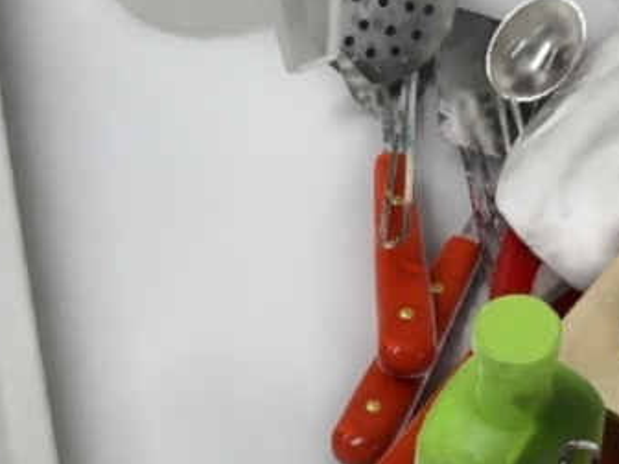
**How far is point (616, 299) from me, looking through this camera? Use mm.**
861 mm.

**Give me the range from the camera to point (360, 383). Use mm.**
891 mm.

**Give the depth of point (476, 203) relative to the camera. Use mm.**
939 mm.

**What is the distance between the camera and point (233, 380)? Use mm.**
908 mm.

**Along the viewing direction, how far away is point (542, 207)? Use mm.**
912 mm.

